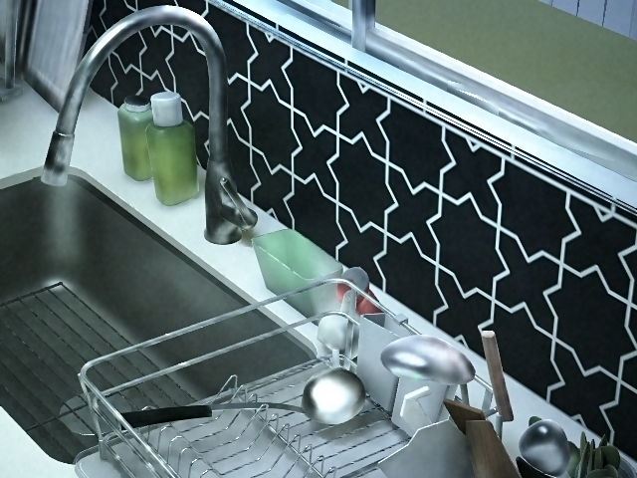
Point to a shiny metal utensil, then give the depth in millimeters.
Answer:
(547, 442), 1315 millimeters

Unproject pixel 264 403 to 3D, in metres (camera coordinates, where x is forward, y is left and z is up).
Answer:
(1.717, 0.064, -0.196)

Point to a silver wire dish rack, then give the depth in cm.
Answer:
(103, 451), 171.3 cm

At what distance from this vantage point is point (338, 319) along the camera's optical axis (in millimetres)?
1896

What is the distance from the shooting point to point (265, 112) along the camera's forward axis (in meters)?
2.150

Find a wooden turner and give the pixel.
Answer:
(488, 463)

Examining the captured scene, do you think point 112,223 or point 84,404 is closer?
point 84,404

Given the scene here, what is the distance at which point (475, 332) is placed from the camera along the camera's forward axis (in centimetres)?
189.8

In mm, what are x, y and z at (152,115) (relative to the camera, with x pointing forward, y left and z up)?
(2297, 263, 197)

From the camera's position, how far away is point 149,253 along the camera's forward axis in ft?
7.307

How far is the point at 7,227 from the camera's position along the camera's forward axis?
2.387 m

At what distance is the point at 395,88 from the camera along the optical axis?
6.141 ft

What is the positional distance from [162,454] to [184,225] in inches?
21.73

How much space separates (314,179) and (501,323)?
0.396 metres

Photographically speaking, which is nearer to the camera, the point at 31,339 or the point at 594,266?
the point at 594,266

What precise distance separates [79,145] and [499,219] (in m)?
0.915

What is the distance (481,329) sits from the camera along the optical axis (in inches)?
74.24

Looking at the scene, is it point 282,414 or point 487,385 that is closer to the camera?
point 487,385

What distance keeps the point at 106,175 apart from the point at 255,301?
44.7 centimetres

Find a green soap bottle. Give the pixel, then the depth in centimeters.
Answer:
[182, 164], 223.9 centimeters

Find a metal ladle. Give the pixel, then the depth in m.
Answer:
(428,358), 1.372 m

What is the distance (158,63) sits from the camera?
7.824 feet
